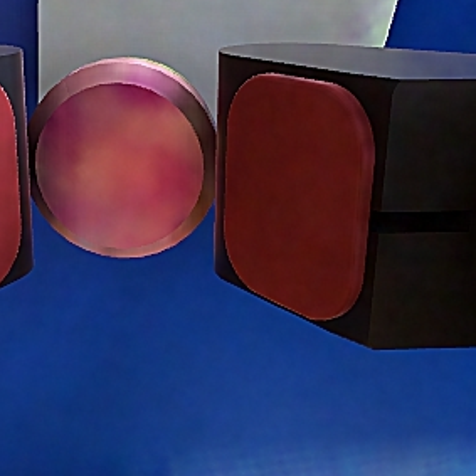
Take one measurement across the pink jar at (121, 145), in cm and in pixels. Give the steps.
Physical size ≈ 3.6 cm
Endpoints: (121, 57), (121, 256)
Apparent size = 256 - 57 = 199 px
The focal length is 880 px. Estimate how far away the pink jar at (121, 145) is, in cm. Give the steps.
Distance = focal length · physical size / apparent size = 880 · 3.6 / 199 = 15.9 cm
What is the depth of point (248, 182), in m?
0.137
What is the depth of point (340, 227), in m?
0.121
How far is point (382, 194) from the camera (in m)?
0.117
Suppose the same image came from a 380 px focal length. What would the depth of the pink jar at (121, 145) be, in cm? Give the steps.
Distance = focal length · physical size / apparent size = 380 · 3.6 / 199 = 6.9 cm
